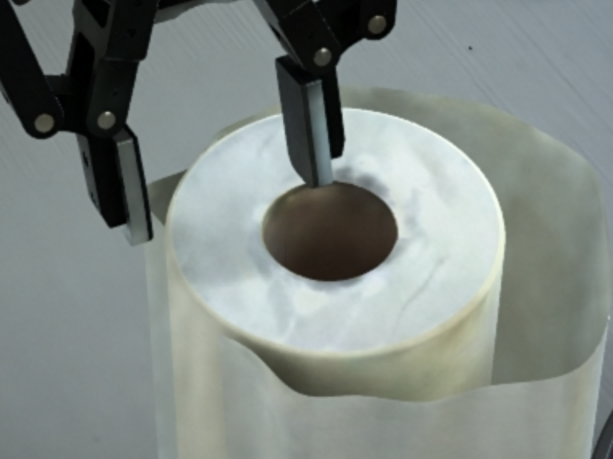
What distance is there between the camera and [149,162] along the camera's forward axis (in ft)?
3.679

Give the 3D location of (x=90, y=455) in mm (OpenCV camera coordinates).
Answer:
(-94, 99, 1001)

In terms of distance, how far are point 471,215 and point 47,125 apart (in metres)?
0.147

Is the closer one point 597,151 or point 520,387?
point 520,387

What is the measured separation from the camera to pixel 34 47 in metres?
1.176

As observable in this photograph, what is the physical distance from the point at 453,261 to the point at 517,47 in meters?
0.490

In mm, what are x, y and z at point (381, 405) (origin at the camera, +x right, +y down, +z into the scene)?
(22, 51, 671)

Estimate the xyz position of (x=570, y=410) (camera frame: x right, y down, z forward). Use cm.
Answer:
(7.9, 5.4, 69.1)

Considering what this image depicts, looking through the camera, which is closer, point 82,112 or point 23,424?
point 82,112

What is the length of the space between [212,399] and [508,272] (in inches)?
5.28

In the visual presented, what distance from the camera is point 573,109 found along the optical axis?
114.9cm

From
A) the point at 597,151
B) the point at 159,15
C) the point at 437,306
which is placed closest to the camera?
the point at 159,15

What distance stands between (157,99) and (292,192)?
0.433 m

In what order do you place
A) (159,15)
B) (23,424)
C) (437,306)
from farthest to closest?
1. (23,424)
2. (437,306)
3. (159,15)

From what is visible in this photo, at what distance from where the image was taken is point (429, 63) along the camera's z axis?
3.840 ft

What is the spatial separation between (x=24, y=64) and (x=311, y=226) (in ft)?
0.472

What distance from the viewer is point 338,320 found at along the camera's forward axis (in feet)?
2.256

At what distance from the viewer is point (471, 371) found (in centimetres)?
71.9

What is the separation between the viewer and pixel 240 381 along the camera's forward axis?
0.697 meters

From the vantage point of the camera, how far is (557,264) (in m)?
0.780

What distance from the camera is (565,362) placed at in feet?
2.639

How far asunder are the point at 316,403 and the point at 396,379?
0.032 m

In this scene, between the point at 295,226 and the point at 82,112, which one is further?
the point at 295,226
